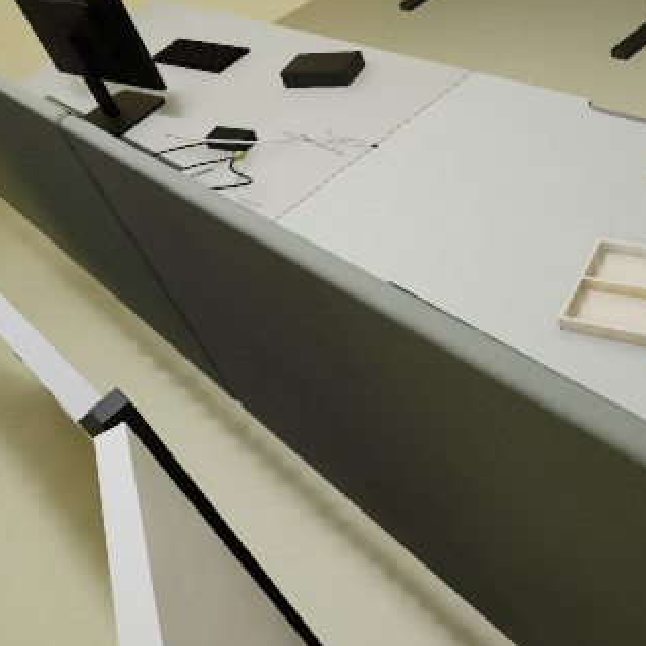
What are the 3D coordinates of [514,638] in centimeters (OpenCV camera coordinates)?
(28.5, 46.6, 119.9)

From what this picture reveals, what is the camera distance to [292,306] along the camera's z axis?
0.93 metres

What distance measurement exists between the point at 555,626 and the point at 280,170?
1108 millimetres

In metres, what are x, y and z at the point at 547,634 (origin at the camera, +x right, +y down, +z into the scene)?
(0.289, 0.398, 1.033)

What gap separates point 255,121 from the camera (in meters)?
1.95

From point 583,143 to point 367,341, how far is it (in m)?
0.85

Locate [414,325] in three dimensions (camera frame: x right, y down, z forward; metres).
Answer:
(0.080, 0.001, 0.685)

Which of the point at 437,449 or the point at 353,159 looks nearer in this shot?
the point at 437,449

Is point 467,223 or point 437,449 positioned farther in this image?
point 467,223

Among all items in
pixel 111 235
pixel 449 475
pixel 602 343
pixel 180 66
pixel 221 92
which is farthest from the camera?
pixel 180 66

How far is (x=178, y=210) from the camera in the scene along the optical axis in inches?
41.26

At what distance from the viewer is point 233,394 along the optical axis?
177.2 centimetres

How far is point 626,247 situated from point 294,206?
0.69 metres

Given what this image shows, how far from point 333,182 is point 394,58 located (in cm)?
51.0

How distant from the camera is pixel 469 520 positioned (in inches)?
37.65

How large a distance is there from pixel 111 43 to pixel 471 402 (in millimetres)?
1665

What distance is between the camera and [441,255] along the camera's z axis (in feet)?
4.45

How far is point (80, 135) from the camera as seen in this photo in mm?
1214

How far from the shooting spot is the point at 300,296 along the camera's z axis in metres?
0.88

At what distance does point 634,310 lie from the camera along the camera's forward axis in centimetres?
112.2

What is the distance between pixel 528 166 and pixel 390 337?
83.4cm

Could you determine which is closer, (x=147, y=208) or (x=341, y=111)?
(x=147, y=208)

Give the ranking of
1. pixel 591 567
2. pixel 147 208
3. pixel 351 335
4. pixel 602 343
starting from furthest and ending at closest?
1. pixel 147 208
2. pixel 602 343
3. pixel 351 335
4. pixel 591 567
